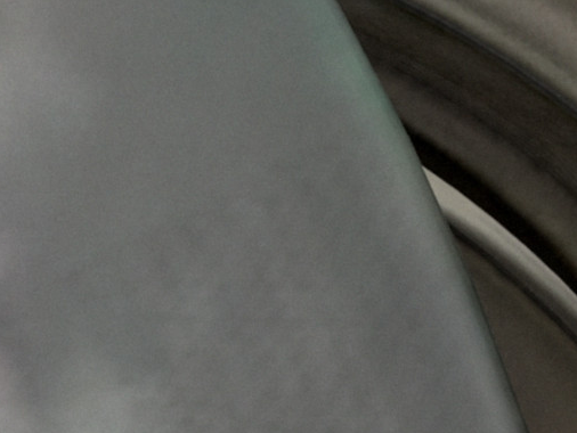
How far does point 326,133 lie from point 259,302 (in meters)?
0.013

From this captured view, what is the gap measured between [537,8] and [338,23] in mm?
81

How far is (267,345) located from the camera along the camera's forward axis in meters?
0.067

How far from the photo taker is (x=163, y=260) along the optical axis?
2.66 inches

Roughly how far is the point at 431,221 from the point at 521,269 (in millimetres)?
69

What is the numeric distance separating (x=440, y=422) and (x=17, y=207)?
32 mm

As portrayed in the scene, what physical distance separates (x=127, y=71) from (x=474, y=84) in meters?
0.092

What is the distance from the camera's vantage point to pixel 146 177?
6.8 centimetres

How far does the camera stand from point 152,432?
67 mm

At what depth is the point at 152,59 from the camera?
0.068 meters

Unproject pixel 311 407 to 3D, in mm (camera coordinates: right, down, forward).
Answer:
(2, 13, 67)

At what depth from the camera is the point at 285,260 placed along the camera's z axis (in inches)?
2.66

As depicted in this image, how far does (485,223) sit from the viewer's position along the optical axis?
0.138 meters

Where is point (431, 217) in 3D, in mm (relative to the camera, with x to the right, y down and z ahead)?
(10, 0, 68)

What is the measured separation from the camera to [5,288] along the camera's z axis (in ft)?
0.221

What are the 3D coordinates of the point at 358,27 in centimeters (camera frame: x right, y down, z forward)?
(1.1, -3.0, 15.2)

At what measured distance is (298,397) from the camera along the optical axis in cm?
6.7

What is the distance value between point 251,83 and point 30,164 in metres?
0.017
